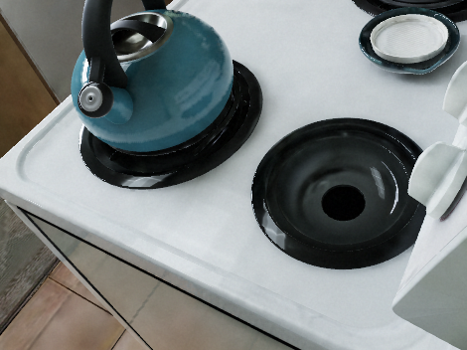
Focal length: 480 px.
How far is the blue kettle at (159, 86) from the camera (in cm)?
51.2
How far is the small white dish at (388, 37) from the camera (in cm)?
59.2
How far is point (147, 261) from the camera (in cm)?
48.5
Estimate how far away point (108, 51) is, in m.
0.485
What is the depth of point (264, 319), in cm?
42.4
